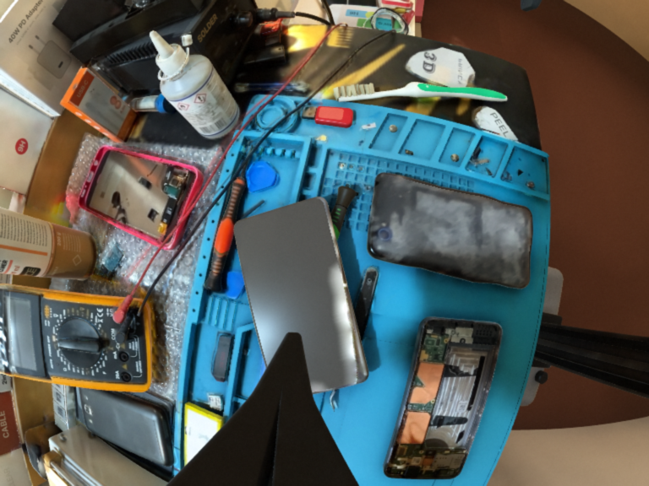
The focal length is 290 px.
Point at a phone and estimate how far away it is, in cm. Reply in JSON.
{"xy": [303, 254], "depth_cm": 20.2}
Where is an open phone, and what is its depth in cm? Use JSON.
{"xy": [469, 369], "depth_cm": 19.6}
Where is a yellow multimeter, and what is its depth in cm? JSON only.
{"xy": [101, 341], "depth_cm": 18.3}
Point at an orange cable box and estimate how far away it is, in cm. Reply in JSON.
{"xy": [89, 100], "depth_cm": 18.9}
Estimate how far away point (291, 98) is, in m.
0.243
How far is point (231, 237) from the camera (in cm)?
22.3
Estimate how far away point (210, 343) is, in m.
0.218
